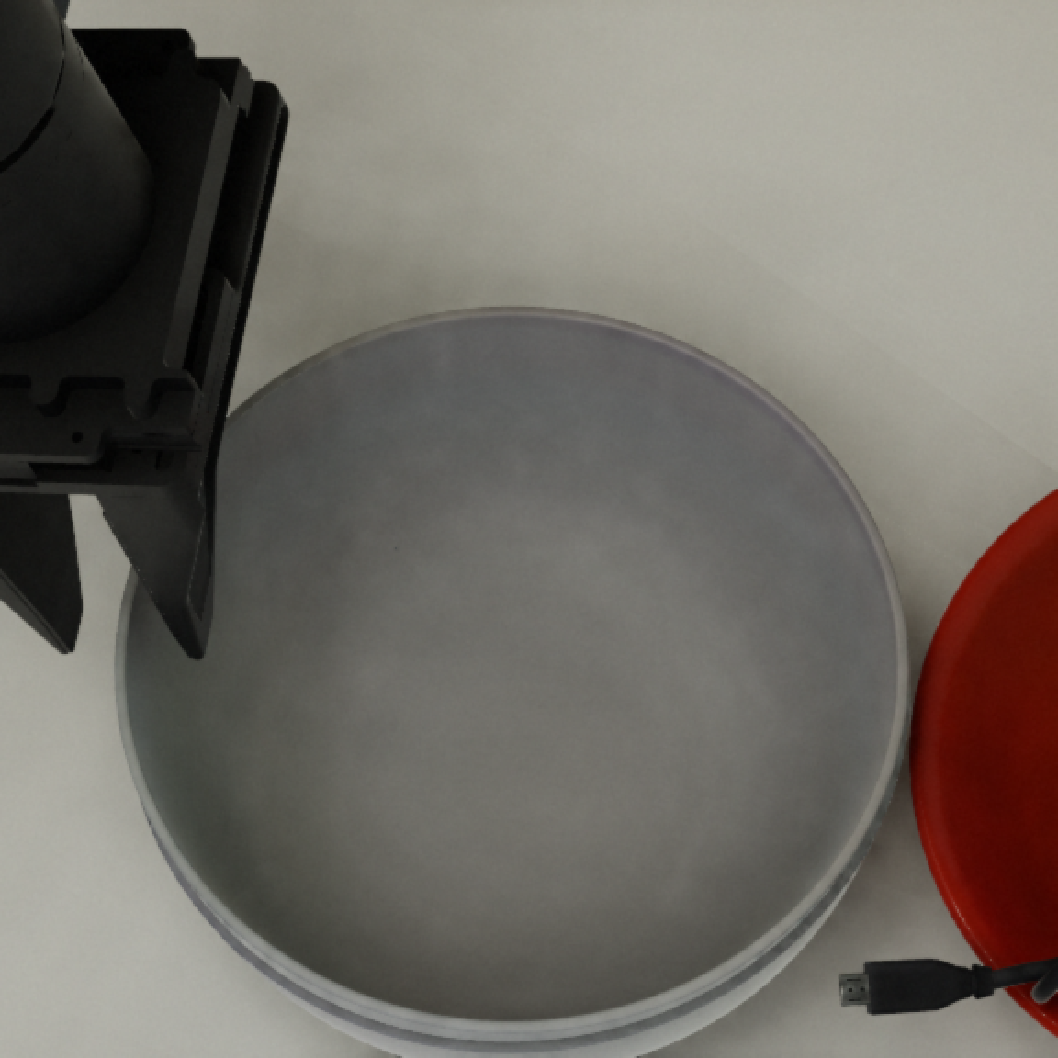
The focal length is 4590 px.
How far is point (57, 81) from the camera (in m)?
0.88
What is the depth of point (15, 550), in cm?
97.7
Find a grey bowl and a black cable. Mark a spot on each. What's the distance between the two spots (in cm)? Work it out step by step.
Grey bowl: at (546, 728), depth: about 104.4 cm
Black cable: at (930, 992), depth: about 95.6 cm
Offset across the image: about 9.2 cm
Depth offset = 104.4 - 95.6 = 8.8 cm
Total distance = sqrt(offset across the image^2 + depth offset^2) = sqrt(9.2^2 + 8.8^2) = 12.7 cm
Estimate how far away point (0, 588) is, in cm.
97.9
